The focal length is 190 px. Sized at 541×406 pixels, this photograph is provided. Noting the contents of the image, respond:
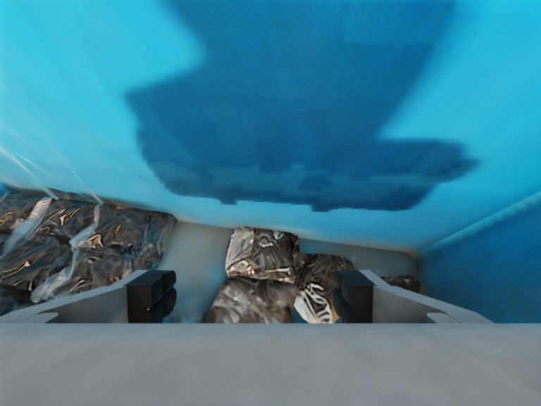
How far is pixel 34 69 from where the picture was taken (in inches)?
3.91

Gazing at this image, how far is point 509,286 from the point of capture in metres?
0.121

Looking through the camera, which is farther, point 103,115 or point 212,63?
point 103,115

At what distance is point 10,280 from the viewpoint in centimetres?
18.2

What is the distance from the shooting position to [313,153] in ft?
0.383

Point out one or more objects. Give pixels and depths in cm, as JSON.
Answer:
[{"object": "packed plastic packet", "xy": [112, 235], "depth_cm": 20.8}]

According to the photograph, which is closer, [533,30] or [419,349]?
[419,349]

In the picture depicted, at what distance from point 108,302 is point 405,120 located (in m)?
0.140

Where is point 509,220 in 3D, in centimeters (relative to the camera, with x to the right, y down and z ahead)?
(15.8, 1.1, 12.6)

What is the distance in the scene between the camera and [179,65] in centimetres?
8.6

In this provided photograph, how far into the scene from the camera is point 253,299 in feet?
0.585

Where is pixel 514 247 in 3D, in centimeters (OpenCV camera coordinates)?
(15.6, 2.8, 12.2)

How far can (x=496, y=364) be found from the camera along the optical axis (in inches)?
0.99

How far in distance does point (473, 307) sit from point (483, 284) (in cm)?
2.0

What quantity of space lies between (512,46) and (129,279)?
0.157 m

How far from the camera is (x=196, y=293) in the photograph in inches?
7.83

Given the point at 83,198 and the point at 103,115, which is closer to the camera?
the point at 103,115

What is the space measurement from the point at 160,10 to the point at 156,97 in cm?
4.0
